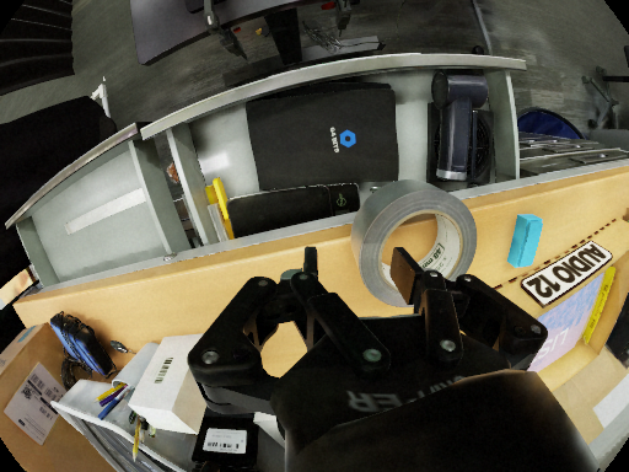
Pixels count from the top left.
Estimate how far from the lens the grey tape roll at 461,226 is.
Roughly 19.8 centimeters.
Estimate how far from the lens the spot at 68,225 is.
Roughly 39.9 centimeters.
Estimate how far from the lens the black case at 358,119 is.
Roughly 31.3 centimeters.
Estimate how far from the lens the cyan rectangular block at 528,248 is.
Roughly 23.6 centimeters.
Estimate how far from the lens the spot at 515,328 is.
Roughly 7.5 centimeters.
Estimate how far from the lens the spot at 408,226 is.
Roughly 25.0 centimeters.
